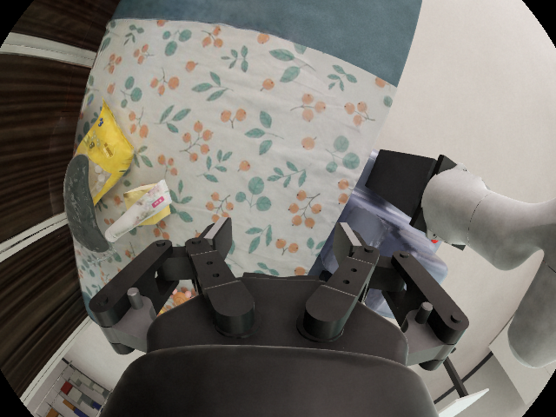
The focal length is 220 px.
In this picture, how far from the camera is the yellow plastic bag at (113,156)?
0.377 m
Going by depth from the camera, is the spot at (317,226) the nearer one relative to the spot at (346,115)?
Nope
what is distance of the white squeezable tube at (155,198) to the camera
0.355 m
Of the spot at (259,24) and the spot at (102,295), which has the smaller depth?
The spot at (102,295)
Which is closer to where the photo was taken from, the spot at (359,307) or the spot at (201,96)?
The spot at (359,307)
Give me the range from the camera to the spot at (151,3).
0.296 m
